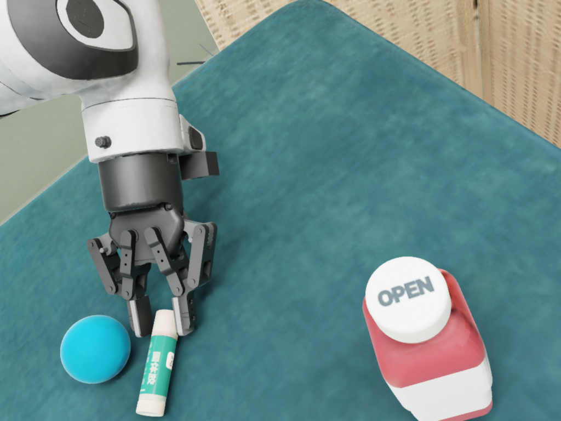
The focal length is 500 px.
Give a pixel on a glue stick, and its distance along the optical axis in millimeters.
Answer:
[164, 358], 468 millimeters

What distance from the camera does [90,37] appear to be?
0.38m

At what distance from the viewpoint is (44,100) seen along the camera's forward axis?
0.42 meters

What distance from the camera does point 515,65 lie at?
0.99 meters

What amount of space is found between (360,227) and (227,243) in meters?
0.14

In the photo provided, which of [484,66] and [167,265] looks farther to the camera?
[484,66]

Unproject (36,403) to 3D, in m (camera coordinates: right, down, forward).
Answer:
(-0.254, 0.200, 0.521)

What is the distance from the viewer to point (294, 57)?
25.58 inches

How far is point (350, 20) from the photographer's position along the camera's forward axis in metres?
0.65

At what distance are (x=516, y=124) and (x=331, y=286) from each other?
0.24 meters

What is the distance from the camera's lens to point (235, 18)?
2.573 feet

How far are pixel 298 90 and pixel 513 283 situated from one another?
0.34m

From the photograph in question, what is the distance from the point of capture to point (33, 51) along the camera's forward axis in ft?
1.17

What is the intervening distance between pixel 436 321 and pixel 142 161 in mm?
306

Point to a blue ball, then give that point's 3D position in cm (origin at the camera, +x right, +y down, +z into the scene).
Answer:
(82, 351), at (-18.0, 12.9, 45.6)

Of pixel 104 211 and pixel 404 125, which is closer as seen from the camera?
pixel 404 125

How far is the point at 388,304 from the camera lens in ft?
0.79

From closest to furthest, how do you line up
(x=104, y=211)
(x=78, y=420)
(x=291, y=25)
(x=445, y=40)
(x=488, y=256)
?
(x=488, y=256)
(x=78, y=420)
(x=104, y=211)
(x=291, y=25)
(x=445, y=40)

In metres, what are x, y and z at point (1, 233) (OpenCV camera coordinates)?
(-0.383, 0.032, 0.687)
